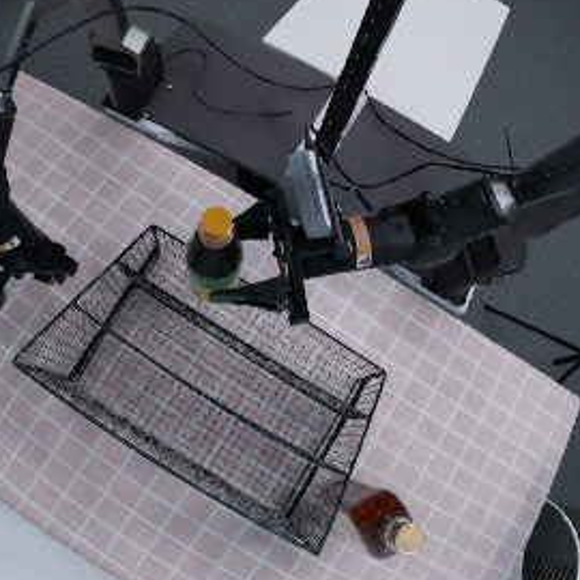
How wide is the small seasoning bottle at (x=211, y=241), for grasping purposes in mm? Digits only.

54

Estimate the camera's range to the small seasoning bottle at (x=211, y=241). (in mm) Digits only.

409

